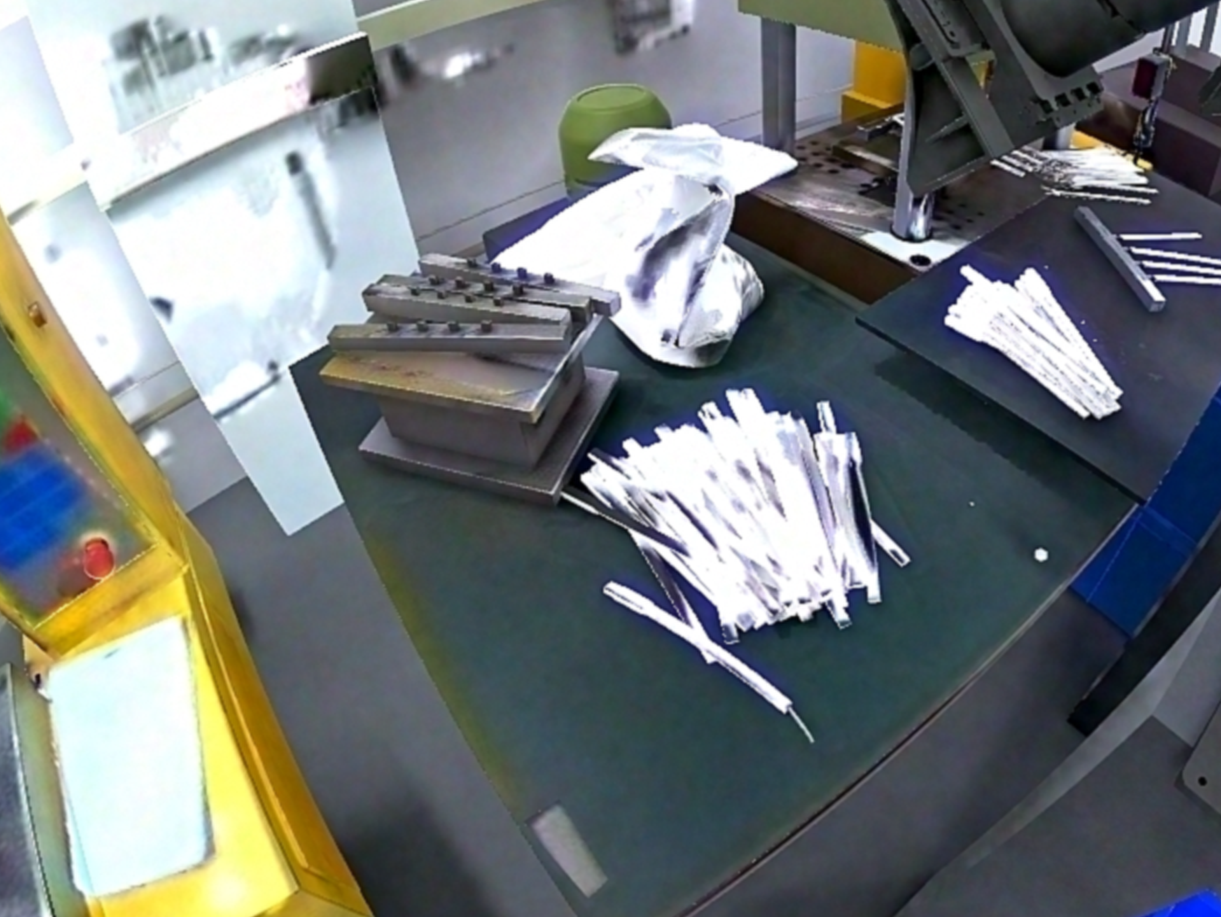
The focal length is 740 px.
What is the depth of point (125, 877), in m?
0.393
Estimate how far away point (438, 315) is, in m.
0.592
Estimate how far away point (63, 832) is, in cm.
39.3
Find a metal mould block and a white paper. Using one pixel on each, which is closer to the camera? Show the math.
Metal mould block: at (462, 420), depth ~ 58.4 cm
White paper: at (137, 674), depth ~ 52.3 cm
Compare the depths: 52.3 < 58.4
Answer: white paper
